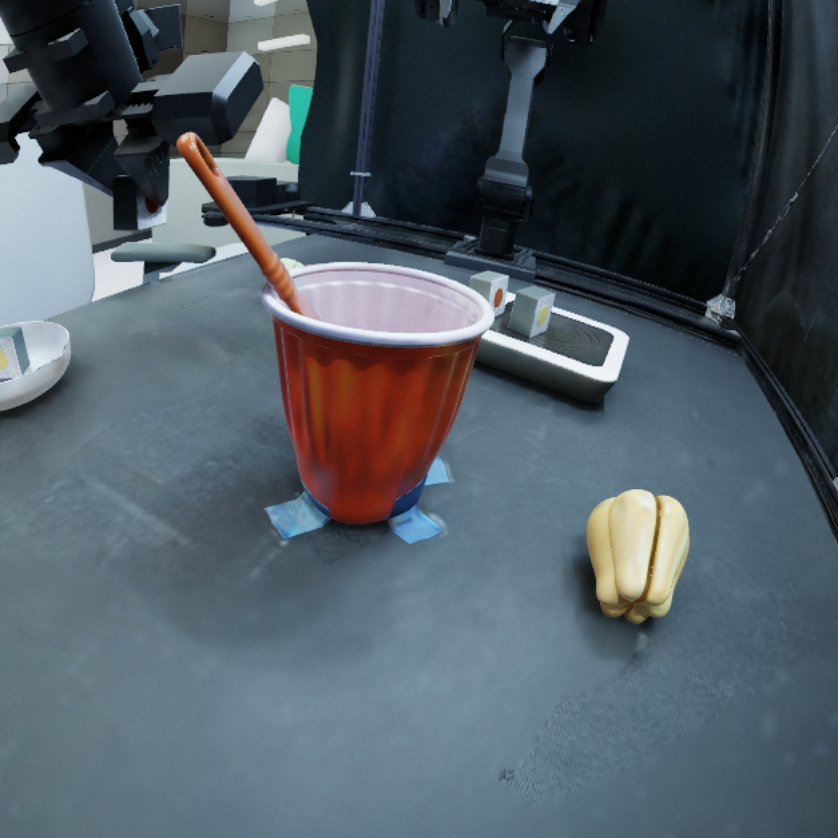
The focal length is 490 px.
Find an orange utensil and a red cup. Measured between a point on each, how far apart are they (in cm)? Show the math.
Orange utensil: at (218, 189), depth ≈ 16.2 cm
Red cup: at (376, 370), depth ≈ 17.4 cm
Difference across the image ≈ 8.8 cm
Depth difference = 17.4 - 16.2 = 1.2 cm
Total distance = √(difference across the image² + depth difference²) = √(8.8² + 1.2²) = 8.9 cm
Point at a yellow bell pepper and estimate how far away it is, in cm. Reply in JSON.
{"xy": [675, 540], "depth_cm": 17.8}
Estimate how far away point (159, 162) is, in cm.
26.2
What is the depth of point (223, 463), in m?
0.27
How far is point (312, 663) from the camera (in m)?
0.17
